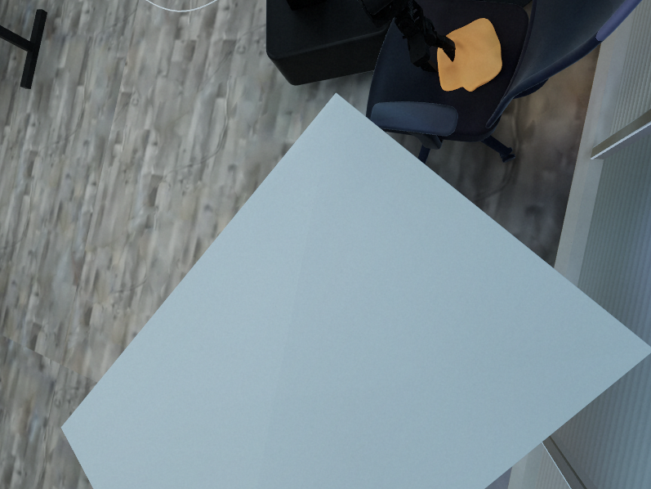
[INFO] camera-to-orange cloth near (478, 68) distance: 36.0 in.
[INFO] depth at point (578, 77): 46.9 in.
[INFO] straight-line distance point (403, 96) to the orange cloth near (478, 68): 9.8 in.
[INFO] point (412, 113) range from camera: 32.5 in.
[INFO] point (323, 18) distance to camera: 50.4 in.
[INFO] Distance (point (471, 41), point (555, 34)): 12.2 in.
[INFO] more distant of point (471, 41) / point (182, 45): Point (182, 45).
